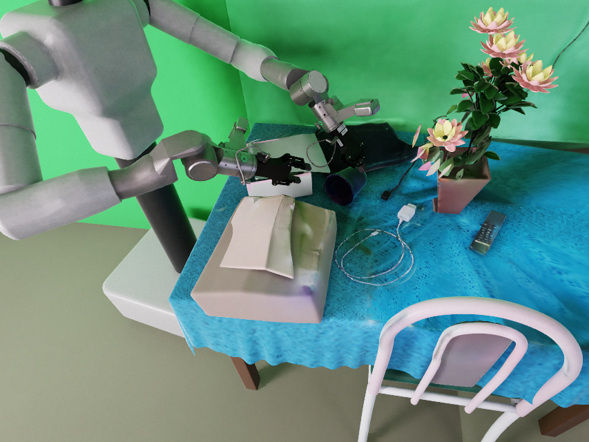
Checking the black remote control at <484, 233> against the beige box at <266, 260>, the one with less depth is the beige box.
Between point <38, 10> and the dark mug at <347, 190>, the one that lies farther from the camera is the dark mug at <347, 190>.
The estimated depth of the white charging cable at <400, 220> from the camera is 98.0 centimetres.
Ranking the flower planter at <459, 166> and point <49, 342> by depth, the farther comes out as point <49, 342>.
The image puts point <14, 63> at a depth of 74.6 centimetres.
